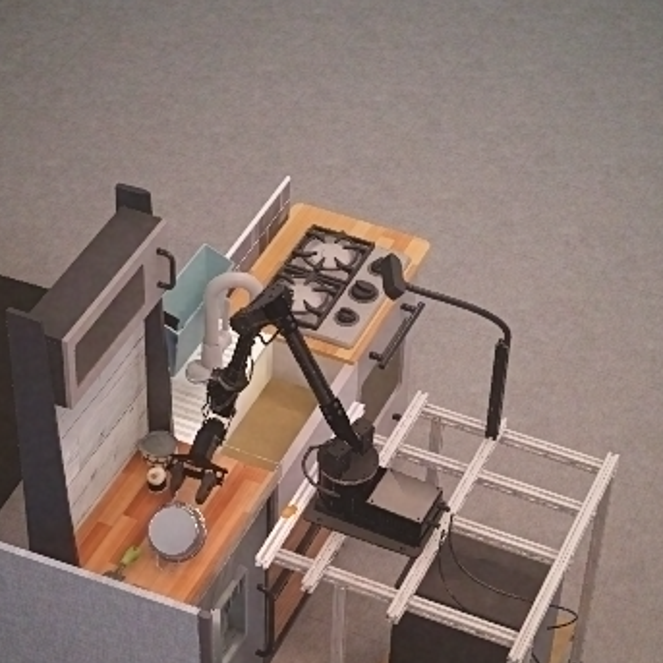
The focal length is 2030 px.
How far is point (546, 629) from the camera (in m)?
3.40
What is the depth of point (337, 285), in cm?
377.4
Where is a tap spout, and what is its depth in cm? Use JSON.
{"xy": [209, 308], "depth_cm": 348.2}
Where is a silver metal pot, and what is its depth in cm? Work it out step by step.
Pixel: (184, 530)
Edges: (154, 554), (199, 510)
Apparent size = sqrt((199 - 154)^2 + (554 - 510)^2) = 63 px
Real size: about 10.1 cm
Depth = focal length * real size / apparent size = 2030 * 10.1 / 63 = 325.4 cm
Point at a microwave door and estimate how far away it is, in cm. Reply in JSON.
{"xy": [132, 306], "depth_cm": 313.4}
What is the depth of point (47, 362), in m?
2.97
